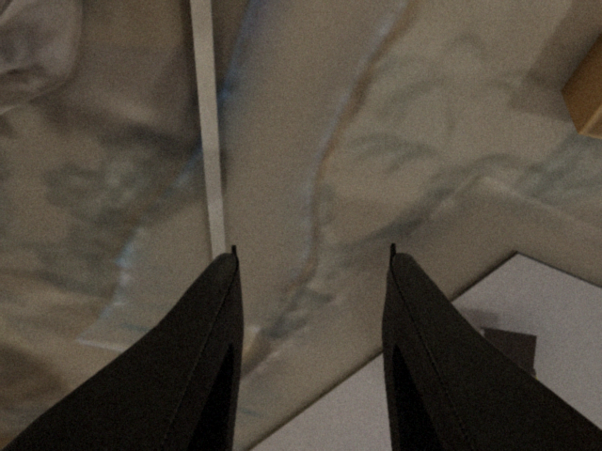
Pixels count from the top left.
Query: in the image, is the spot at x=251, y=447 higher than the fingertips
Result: No
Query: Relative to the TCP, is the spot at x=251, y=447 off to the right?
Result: No
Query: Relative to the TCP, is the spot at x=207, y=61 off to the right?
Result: No
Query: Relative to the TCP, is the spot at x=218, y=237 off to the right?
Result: No
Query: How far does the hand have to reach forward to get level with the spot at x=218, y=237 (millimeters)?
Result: Approximately 51 mm
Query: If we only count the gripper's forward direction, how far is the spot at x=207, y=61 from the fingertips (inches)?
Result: Approximately 1.4 in
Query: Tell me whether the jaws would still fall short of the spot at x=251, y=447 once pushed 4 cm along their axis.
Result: Yes
